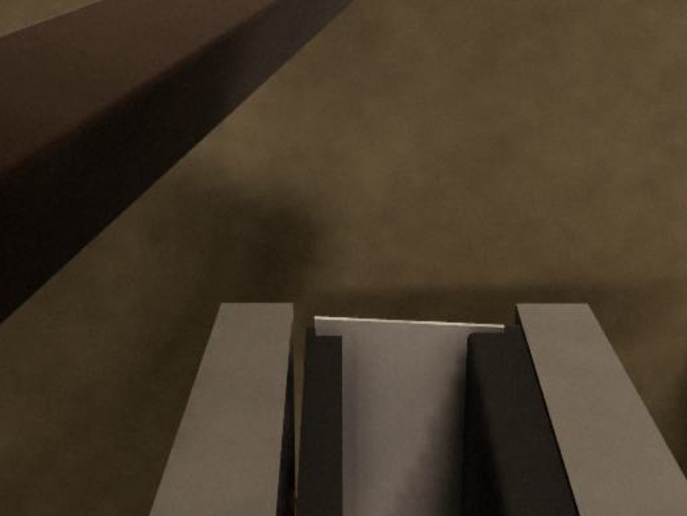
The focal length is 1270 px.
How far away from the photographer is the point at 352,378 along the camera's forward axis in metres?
0.071

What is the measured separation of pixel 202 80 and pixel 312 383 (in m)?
0.324

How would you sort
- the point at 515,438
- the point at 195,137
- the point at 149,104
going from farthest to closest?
the point at 195,137 > the point at 149,104 > the point at 515,438

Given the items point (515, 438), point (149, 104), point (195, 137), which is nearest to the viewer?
point (515, 438)

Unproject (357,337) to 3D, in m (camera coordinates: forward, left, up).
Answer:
(0.070, -0.001, -0.004)

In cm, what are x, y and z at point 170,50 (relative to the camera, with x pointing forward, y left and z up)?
(35.2, 4.8, 5.8)

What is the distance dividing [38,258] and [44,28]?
8.9 cm

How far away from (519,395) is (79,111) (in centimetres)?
22.4

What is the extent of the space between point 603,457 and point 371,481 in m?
0.019

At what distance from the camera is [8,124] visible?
0.826ft

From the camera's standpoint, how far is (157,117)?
33.6 centimetres

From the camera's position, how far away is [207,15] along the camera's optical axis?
413mm

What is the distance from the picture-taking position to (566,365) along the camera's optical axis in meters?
0.065

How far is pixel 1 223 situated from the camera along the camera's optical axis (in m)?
0.234

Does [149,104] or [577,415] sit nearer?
[577,415]

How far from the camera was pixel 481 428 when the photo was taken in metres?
0.063

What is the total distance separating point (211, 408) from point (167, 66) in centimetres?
28.2

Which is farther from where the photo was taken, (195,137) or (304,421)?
(195,137)

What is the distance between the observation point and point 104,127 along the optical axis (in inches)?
11.18

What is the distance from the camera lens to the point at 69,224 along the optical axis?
28.3 centimetres

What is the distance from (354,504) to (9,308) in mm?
198

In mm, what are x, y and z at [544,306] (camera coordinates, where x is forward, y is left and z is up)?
(72, -11, -3)
